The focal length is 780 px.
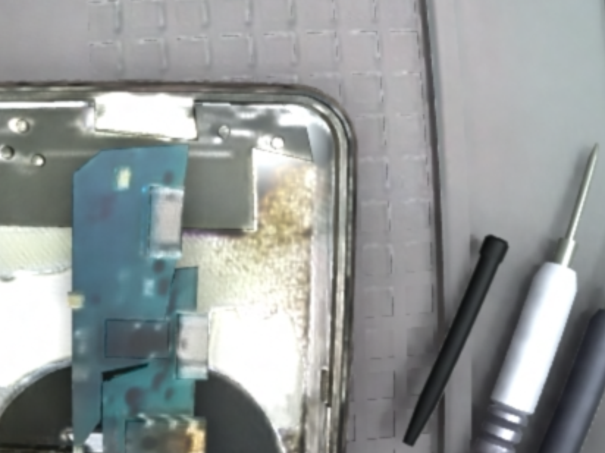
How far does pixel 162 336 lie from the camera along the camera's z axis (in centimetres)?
12.1

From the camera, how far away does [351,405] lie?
134 millimetres

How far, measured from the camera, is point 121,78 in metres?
0.13

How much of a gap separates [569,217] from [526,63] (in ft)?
0.10

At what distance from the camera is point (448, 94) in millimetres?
131

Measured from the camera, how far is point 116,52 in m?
0.13

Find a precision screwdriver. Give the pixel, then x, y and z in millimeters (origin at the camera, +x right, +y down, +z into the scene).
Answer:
(604, 348), at (54, 21, 131)

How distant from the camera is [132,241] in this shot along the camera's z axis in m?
0.12

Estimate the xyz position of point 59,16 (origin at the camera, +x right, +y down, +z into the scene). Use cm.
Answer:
(-4.0, -3.6, 12.4)

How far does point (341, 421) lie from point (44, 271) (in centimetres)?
5.5

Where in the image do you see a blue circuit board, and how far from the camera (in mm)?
[138, 186], 121 mm

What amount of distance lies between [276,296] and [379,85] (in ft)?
0.13

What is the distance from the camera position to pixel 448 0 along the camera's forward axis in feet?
0.43

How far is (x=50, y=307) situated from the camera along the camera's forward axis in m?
0.12

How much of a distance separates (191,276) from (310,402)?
0.098 ft

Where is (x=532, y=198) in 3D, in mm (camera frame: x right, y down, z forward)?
(42, -5, 138)
